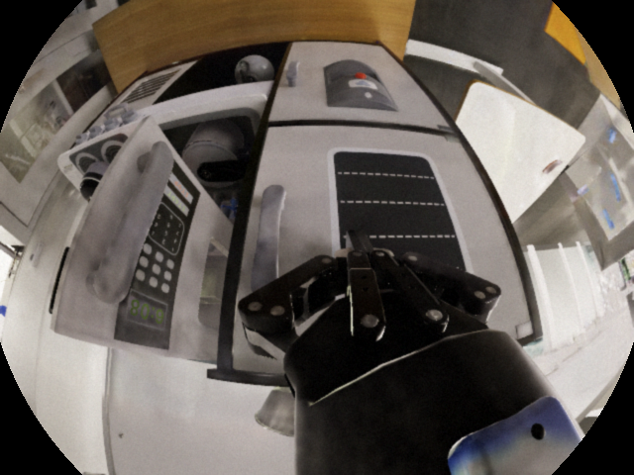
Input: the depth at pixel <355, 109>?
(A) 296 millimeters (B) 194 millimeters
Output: A
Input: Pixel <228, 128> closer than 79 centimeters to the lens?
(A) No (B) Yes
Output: B
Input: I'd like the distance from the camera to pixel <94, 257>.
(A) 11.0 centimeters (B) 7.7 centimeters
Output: B
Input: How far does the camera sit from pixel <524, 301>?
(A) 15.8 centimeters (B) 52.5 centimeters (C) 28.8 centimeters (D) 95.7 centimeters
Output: A
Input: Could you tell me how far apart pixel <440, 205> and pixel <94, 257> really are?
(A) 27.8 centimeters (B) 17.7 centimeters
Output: A
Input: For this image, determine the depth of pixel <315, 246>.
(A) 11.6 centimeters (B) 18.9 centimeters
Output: B
